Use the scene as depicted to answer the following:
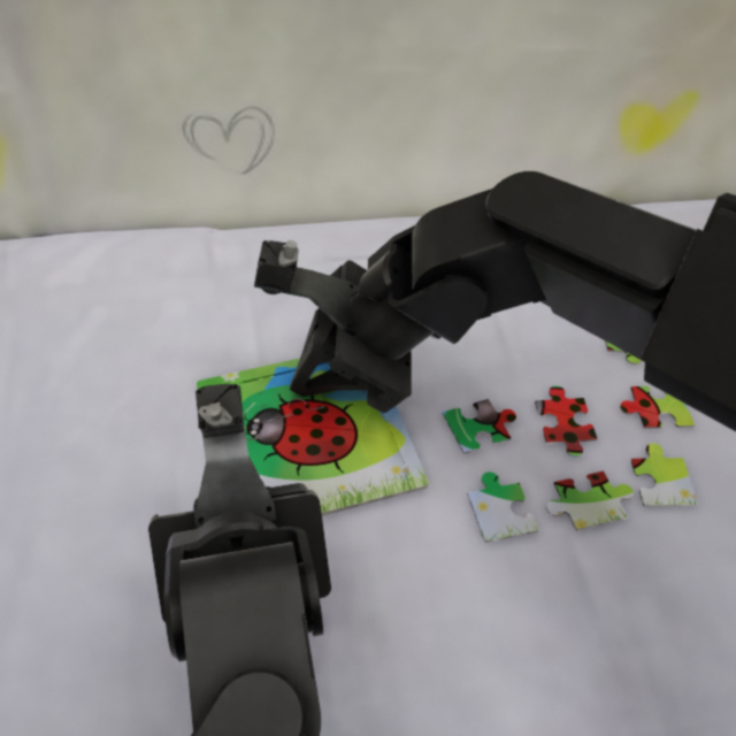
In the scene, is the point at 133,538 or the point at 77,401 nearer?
the point at 133,538

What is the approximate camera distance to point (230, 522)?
466 mm

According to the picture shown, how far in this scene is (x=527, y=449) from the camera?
26.35 inches

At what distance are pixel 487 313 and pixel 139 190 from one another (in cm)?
38.0

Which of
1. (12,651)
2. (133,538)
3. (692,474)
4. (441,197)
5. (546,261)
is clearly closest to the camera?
(546,261)

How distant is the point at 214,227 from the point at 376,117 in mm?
191

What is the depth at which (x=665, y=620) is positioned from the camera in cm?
58.2

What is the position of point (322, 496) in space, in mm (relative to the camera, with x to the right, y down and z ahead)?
(-33, 95, 633)

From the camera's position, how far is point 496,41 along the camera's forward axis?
715 millimetres

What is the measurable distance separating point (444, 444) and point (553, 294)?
0.184 m

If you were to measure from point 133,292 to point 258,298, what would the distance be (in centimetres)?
11.1

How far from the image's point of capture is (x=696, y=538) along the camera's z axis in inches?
24.52

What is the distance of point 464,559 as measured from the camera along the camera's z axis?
60.6 cm

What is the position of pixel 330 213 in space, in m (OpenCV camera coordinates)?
(-0.036, -0.150, 0.832)

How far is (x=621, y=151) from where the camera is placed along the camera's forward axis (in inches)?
32.05

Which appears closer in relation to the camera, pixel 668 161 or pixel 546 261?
pixel 546 261

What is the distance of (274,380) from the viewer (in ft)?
2.295

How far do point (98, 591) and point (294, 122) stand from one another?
41.6 centimetres

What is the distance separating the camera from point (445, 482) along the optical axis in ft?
2.124

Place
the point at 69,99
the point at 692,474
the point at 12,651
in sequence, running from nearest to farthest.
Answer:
the point at 12,651 < the point at 692,474 < the point at 69,99

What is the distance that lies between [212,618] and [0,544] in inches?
10.69

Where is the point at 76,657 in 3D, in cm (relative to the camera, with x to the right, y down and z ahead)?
(-18.8, 18.6, 55.3)

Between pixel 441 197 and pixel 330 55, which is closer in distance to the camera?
pixel 330 55
